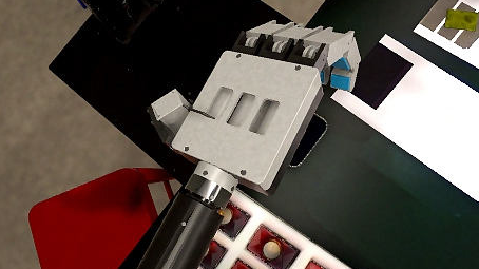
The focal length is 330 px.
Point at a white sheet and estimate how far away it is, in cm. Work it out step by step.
Pixel: (443, 116)
Opposite edges: (404, 149), (454, 78)
Size in pixels = sqrt((454 - 404)**2 + (149 - 78)**2) = 87 px
Real size ~ 11.3 cm
Distance from the camera = focal length * real size / size in pixels = 330 * 11.3 / 87 = 42.9 cm
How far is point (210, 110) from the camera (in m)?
0.320
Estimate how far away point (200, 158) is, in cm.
29.8
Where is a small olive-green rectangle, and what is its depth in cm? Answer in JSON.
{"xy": [457, 17], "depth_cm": 43.7}
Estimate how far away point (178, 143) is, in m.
0.314
